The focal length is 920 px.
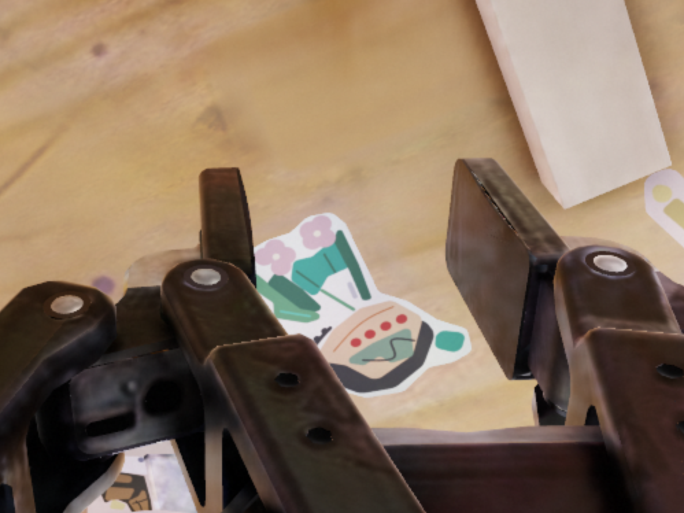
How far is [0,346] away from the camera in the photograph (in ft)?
0.339

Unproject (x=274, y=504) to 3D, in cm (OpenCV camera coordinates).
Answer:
(-0.6, 2.2, 8.3)

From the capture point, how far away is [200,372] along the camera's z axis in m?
0.105

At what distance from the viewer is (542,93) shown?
0.213m

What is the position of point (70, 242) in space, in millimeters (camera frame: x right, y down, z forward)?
(-69, -3, 228)

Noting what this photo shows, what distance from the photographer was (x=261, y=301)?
4.58 inches

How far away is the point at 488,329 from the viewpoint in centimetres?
15.5

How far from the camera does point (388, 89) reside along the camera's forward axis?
222mm

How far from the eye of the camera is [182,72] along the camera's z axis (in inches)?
8.30

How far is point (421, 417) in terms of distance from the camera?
0.274m

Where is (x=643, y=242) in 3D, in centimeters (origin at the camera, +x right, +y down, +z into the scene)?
(7.4, -0.4, 25.5)

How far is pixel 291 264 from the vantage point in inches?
9.51

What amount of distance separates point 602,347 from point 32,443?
0.238ft
